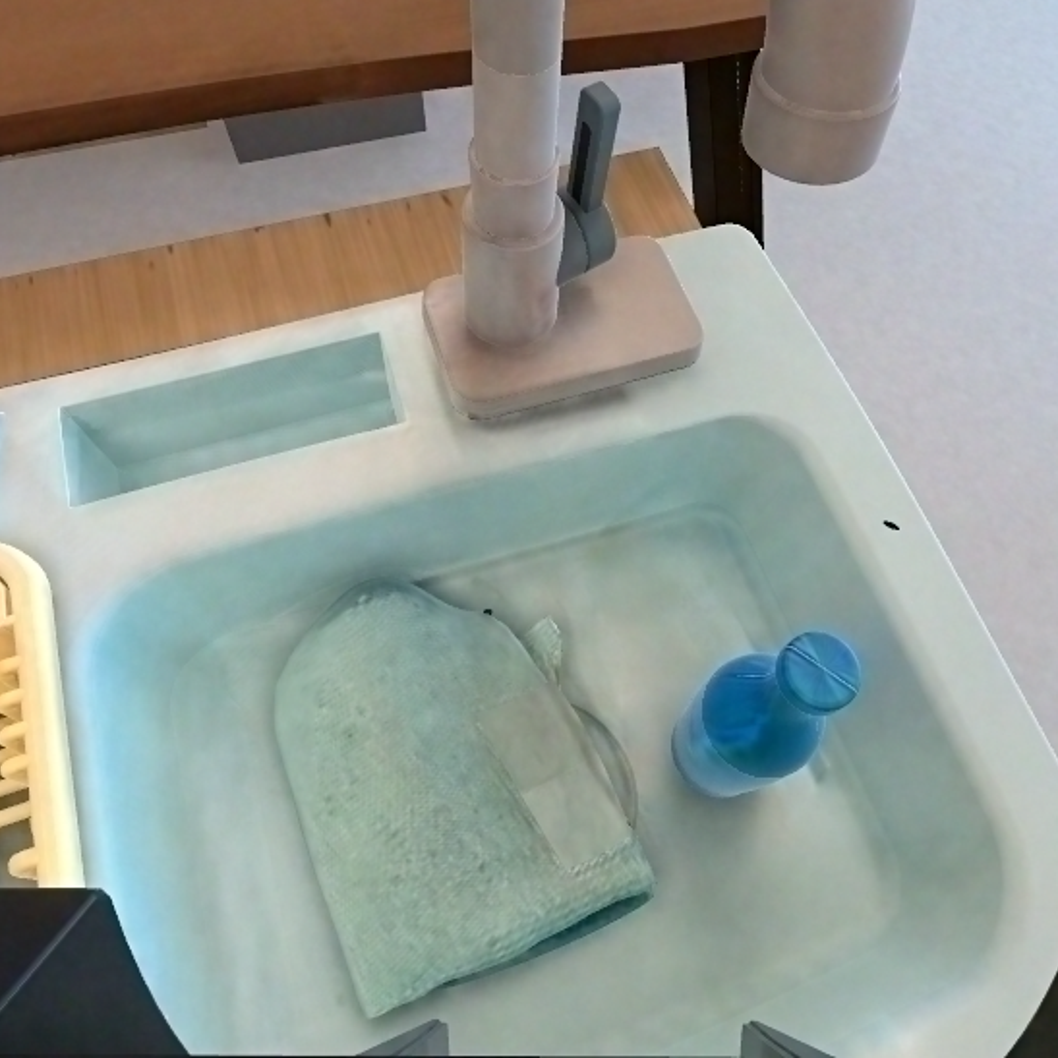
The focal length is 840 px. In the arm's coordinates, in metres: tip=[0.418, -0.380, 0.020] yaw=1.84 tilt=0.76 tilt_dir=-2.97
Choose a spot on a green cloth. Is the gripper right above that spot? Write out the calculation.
Green cloth: at (436, 890)
Where the gripper would land: (561, 991)
Error right in the image ≈ -0.036 m
Error up in the image ≈ 0.026 m
Image right, in the arm's axes = (cos(yaw), sin(yaw)) = (cos(1.84), sin(1.84)) = (-0.266, 0.964)
Image up, in the arm's axes = (-sin(yaw), cos(yaw)) = (-0.964, -0.266)
Move = error right × image right + error up × image up = -0.036 × (-0.266, 0.964) + 0.026 × (-0.964, -0.266) = (-0.015, -0.042) m
Target = tip + move = (0.418, -0.380) + (-0.015, -0.042) = (0.403, -0.422) m
Length of the move = √((-0.015)² + (-0.042)²) = 0.045 m
Lined up (within 0.02 m)? 0.045 ≥ 0.02, so no
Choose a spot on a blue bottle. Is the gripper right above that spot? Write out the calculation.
Blue bottle: at (749, 741)
Where the gripper would land: (561, 991)
Error right in the image ≈ 0.042 m
Error up in the image ≈ 0.058 m
Image right, in the arm's axes = (cos(yaw), sin(yaw)) = (cos(1.84), sin(1.84)) = (-0.266, 0.964)
Image up, in the arm's axes = (-sin(yaw), cos(yaw)) = (-0.964, -0.266)
Move = error right × image right + error up × image up = 0.042 × (-0.266, 0.964) + 0.058 × (-0.964, -0.266) = (-0.067, 0.025) m
Target = tip + move = (0.418, -0.380) + (-0.067, 0.025) = (0.351, -0.355) m
Length of the move = √((-0.067)² + 0.025²) = 0.072 m
Lined up (within 0.02 m)? 0.072 ≥ 0.02, so no
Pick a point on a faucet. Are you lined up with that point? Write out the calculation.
Faucet: at (596, 345)
Where the gripper would land: (561, 991)
Error right in the image ≈ 0.003 m
Error up in the image ≈ 0.174 m
Image right, in the arm's axes = (cos(yaw), sin(yaw)) = (cos(1.84), sin(1.84)) = (-0.266, 0.964)
Image up, in the arm's axes = (-sin(yaw), cos(yaw)) = (-0.964, -0.266)
Move = error right × image right + error up × image up = 0.003 × (-0.266, 0.964) + 0.174 × (-0.964, -0.266) = (-0.169, -0.043) m
Target = tip + move = (0.418, -0.380) + (-0.169, -0.043) = (0.249, -0.423) m
Length of the move = √((-0.169)² + (-0.043)²) = 0.174 m
Lined up (within 0.02 m)? 0.174 ≥ 0.02, so no
